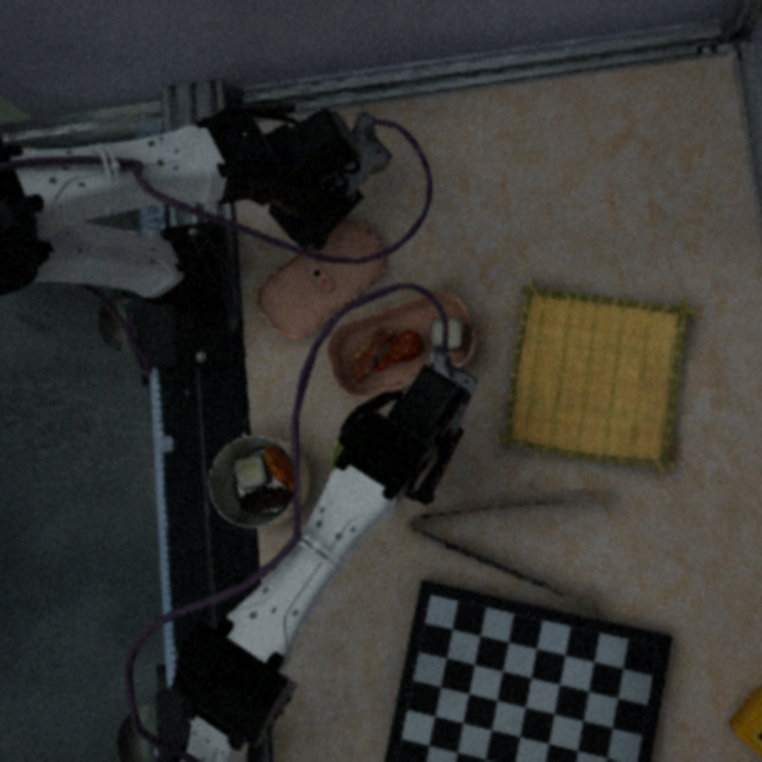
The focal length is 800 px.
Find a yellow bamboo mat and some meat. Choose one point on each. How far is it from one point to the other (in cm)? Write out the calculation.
Yellow bamboo mat: at (602, 359), depth ≈ 104.0 cm
Meat: at (362, 368), depth ≈ 105.1 cm
Offset across the image ≈ 31.5 cm
Depth offset = 105.1 − 104.0 = 1.1 cm
Total distance = √(offset across the image² + depth offset²) = √(31.5² + 1.1²) = 31.5 cm
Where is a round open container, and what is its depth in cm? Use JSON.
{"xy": [221, 494], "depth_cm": 102.4}
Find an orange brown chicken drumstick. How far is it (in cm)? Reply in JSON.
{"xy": [401, 347], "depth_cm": 104.6}
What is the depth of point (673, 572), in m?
1.008
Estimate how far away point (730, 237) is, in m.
1.050
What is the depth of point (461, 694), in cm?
99.3
